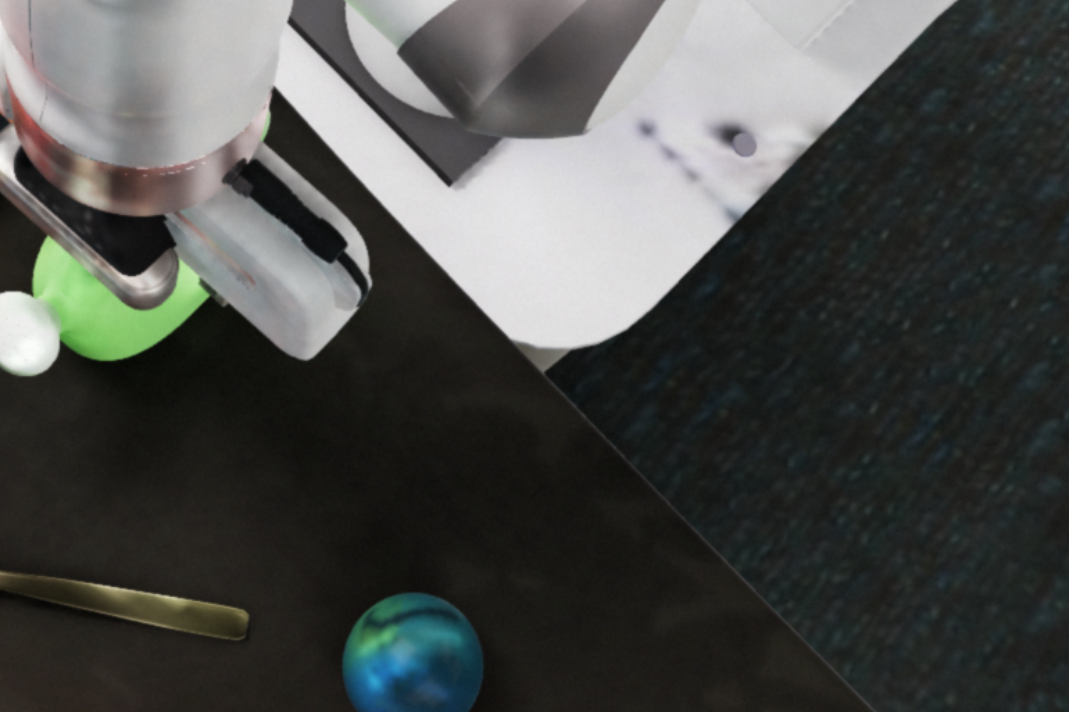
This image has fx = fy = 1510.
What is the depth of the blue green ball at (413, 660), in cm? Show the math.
Actual size ≈ 6.1 cm
Edges: (342, 660), (482, 660)
Apparent size = 482 − 342 = 140 px
Depth = focal length × actual size ÷ apparent size = 1510 × 6.1 ÷ 140 = 65.8 cm
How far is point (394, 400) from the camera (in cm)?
74.6
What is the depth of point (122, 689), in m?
0.675
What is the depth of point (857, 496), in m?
1.382
